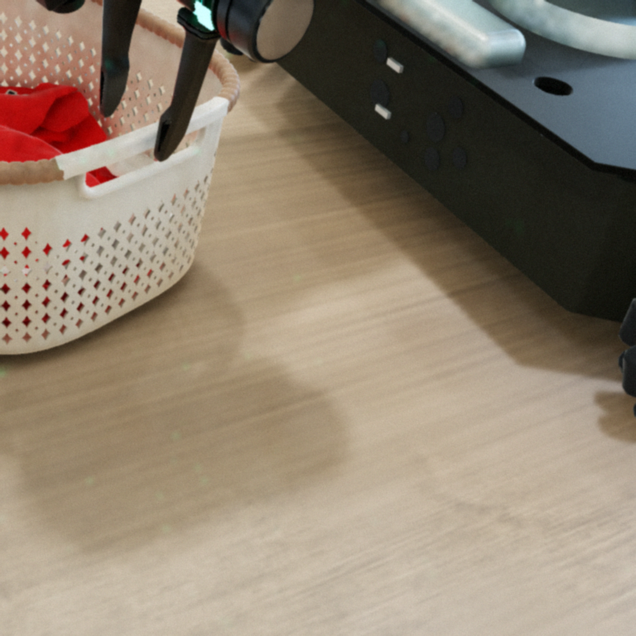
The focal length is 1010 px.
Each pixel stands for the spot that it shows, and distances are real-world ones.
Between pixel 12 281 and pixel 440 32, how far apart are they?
0.34m

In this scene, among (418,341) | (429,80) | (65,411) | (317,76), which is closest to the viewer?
(65,411)

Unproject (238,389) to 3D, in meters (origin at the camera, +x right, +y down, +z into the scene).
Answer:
(-0.049, 0.044, 0.625)

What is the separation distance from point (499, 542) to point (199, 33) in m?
0.31

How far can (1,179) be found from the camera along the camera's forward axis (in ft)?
1.67

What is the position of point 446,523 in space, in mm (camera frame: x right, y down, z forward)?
(72, 115, 567)

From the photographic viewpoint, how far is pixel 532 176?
0.68m

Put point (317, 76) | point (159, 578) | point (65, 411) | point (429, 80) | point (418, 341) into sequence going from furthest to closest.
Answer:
point (317, 76), point (429, 80), point (418, 341), point (65, 411), point (159, 578)

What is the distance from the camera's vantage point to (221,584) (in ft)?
1.67

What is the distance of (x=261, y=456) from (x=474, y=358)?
18.1 centimetres

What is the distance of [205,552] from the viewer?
0.52m

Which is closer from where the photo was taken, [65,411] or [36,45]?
[65,411]

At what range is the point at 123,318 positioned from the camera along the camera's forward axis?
0.66m

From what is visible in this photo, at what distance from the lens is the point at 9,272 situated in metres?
0.56

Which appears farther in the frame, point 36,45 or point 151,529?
point 36,45

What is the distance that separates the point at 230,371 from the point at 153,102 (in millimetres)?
209

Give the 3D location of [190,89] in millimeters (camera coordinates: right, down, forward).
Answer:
(-64, -115, 509)

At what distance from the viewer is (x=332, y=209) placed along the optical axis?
810mm

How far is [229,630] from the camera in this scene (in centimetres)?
49.0

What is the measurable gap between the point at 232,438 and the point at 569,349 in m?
0.26

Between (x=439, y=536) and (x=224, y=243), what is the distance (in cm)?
29.2

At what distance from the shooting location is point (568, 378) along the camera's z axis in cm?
68.8

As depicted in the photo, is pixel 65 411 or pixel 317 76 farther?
pixel 317 76
